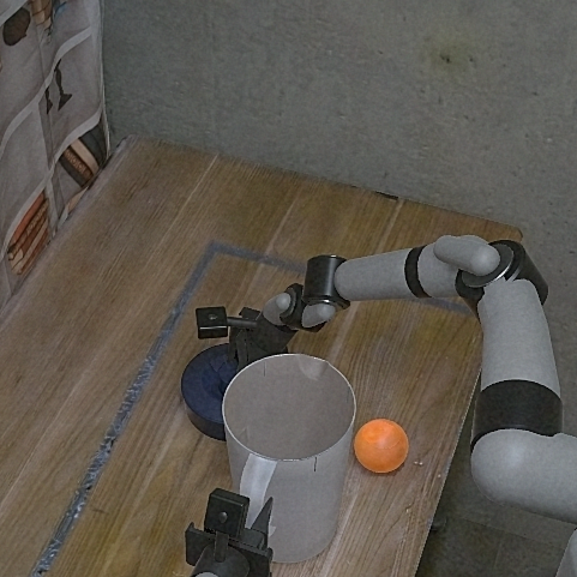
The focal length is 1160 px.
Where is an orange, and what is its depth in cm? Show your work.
Pixel: (388, 437)
Endpoints: (354, 445), (409, 445)
Apparent size = 409 − 354 = 55 px
Actual size ≈ 7.7 cm
Distance = focal length × actual size ÷ apparent size = 1160 × 7.7 ÷ 55 = 162.4 cm
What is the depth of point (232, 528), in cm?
124.9
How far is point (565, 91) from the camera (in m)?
1.774
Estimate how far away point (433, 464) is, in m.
1.667
